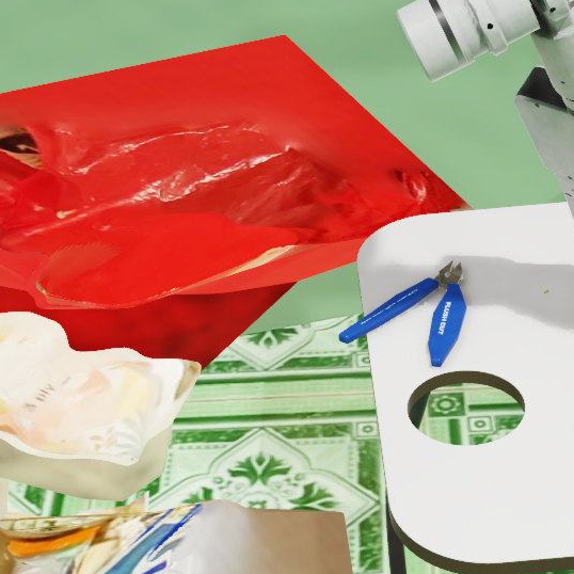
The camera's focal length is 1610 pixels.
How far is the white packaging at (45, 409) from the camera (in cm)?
208.4
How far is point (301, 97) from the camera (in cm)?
222.1
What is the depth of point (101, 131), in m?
2.190
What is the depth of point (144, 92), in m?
2.267
